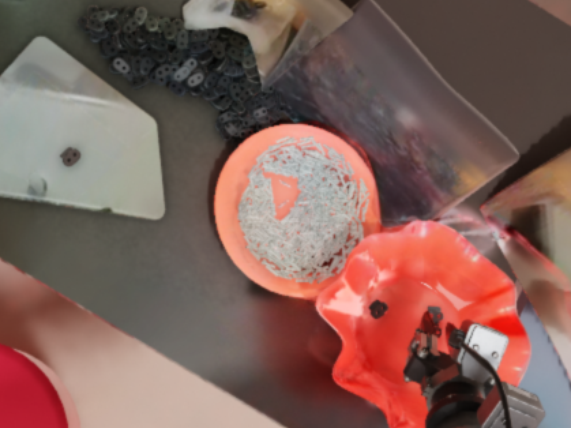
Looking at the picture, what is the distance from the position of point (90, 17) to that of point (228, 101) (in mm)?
185

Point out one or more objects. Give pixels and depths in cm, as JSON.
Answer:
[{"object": "translucent plastic plate", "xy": [111, 171], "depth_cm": 103.6}, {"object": "orange dish", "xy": [243, 160], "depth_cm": 106.0}]

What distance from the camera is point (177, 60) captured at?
106.8 cm

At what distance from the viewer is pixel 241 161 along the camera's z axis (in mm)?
1059

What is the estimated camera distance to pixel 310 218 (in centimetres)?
107.2

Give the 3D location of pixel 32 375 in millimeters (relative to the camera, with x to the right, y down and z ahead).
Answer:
(-323, 206, 1179)

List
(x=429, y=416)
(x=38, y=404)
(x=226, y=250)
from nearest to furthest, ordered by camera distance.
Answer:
(x=429, y=416) → (x=226, y=250) → (x=38, y=404)

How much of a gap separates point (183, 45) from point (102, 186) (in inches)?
7.46

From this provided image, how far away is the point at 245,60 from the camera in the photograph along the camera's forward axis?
1.091 meters

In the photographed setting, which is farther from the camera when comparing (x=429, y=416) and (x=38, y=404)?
(x=38, y=404)

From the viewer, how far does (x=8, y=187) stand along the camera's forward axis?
3.296ft

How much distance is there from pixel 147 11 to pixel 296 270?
346mm

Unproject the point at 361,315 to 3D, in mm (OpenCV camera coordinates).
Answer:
(85, 114, 1068)

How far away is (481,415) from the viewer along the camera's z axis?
2.686 ft

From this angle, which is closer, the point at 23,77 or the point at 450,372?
the point at 450,372

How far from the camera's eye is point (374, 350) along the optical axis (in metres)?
1.062

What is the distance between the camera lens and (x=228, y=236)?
1.030m

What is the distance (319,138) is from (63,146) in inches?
11.46
